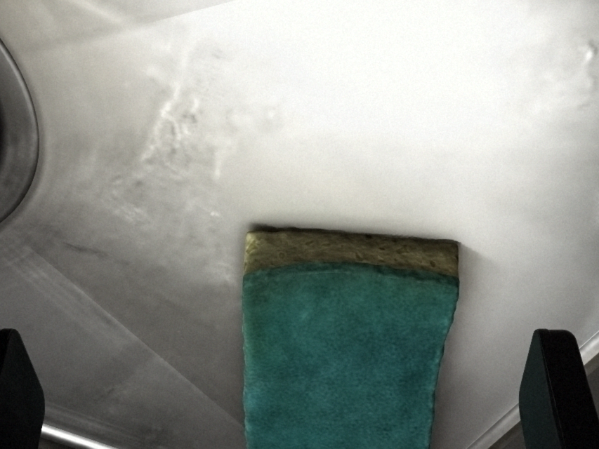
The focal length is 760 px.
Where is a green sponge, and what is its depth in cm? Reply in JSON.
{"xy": [340, 330], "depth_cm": 25.6}
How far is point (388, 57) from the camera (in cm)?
21.7
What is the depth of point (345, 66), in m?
0.220
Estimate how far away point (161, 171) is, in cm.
24.4
